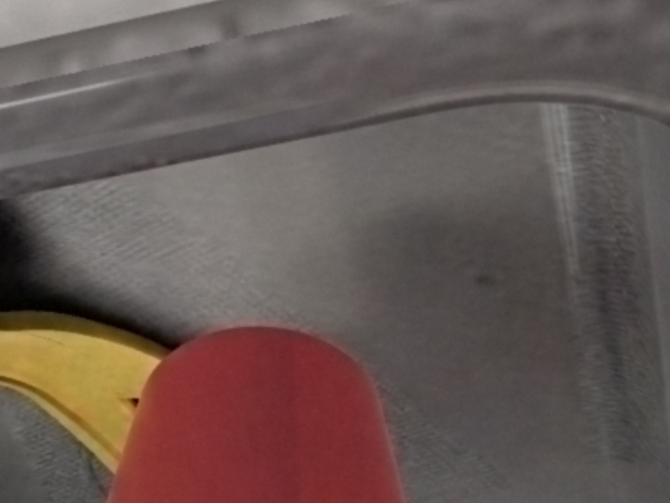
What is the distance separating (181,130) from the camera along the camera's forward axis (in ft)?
0.330

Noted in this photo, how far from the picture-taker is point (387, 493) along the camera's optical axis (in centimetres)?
13.7

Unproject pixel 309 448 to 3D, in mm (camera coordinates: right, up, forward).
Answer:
(-3, -21, 134)

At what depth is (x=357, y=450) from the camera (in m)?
0.138

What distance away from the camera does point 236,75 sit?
0.098 meters

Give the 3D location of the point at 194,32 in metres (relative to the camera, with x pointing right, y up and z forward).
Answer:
(-0.011, 0.017, 0.098)

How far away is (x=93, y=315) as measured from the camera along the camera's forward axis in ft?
0.686

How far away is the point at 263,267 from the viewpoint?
20.4 centimetres

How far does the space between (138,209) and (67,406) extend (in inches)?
1.69

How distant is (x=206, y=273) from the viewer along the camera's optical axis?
0.204 meters

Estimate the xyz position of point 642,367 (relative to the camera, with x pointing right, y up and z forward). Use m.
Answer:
(0.051, -0.019, 0.214)

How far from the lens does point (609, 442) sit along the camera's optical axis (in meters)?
0.232

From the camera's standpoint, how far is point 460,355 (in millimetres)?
218
